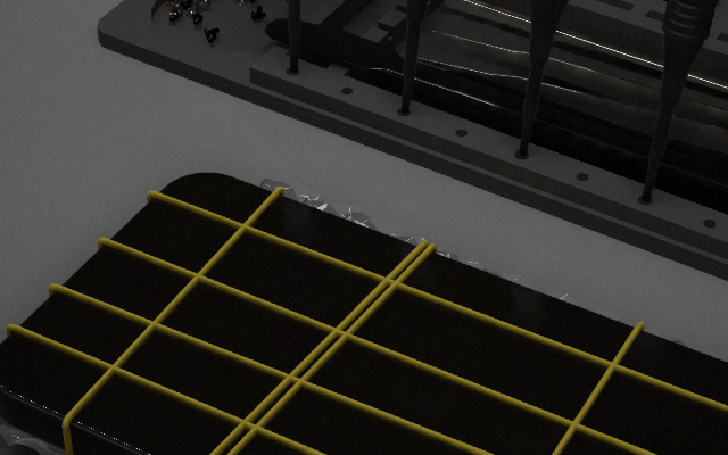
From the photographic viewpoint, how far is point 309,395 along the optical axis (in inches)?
12.90

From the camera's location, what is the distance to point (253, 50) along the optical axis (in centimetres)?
43.7

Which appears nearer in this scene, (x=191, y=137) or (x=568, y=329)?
(x=568, y=329)

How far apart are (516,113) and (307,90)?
0.159 feet

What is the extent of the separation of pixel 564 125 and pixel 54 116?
118mm

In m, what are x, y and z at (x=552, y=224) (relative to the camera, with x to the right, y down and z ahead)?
(0.041, -0.001, 0.395)

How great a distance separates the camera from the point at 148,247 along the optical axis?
358mm

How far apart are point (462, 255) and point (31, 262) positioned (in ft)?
0.30

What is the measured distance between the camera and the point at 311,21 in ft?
1.44

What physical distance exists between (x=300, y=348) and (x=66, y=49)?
0.14 metres

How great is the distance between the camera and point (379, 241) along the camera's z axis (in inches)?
14.17

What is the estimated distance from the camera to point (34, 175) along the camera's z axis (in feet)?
1.33

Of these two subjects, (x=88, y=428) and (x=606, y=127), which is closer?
(x=88, y=428)

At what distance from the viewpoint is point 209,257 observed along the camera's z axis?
0.36 m

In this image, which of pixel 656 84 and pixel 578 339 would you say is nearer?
pixel 578 339

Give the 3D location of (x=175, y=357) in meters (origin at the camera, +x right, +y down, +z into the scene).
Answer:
(-0.034, 0.024, 0.335)

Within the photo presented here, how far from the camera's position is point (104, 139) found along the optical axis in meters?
0.42
